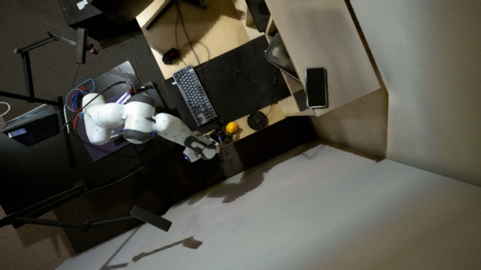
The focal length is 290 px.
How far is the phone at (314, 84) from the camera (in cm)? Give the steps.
Physical size ≈ 14.2 cm
Edges: (314, 67), (316, 107)
Size in the image = sqrt((316 - 314)^2 + (107 - 67)^2) = 40 px
Distance = focal length * physical size / size in the image = 290 * 14.2 / 40 = 103.0 cm
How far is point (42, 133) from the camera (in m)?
1.84
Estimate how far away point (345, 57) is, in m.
1.06
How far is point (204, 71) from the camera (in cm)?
180.7
